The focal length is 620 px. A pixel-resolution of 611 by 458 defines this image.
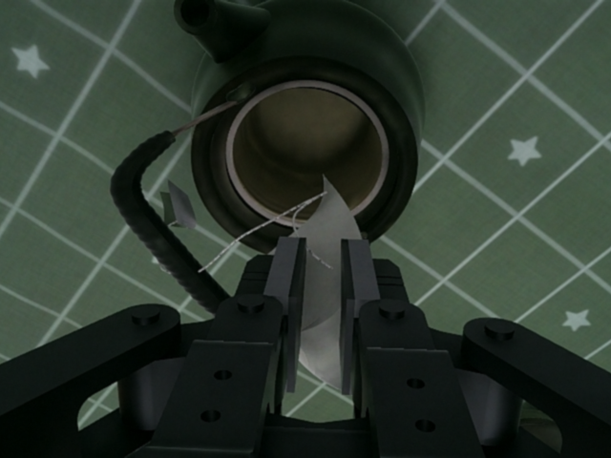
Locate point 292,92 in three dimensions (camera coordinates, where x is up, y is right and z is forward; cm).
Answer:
(5.4, -0.5, 24.7)

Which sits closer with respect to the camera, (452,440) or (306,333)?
(452,440)

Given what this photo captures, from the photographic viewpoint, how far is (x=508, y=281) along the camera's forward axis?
0.307 m

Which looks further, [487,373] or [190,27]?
[190,27]

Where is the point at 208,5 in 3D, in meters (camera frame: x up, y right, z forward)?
(0.069, -0.030, 0.191)

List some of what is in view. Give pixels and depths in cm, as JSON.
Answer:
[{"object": "black kettle", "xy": [391, 73], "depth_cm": 20.7}]

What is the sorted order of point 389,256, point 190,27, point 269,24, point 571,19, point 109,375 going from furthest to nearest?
point 389,256, point 571,19, point 269,24, point 190,27, point 109,375

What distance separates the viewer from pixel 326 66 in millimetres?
191

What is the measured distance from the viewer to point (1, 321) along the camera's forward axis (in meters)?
0.337

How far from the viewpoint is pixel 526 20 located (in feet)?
0.787

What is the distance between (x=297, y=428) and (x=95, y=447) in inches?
1.68

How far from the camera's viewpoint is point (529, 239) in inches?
11.55

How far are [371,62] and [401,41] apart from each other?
38 millimetres

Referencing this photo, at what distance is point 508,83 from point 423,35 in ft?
0.135

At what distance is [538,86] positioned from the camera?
0.254 meters

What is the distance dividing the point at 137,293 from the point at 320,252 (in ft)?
0.621

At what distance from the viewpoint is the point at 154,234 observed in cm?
18.1

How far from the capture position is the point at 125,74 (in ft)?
0.850
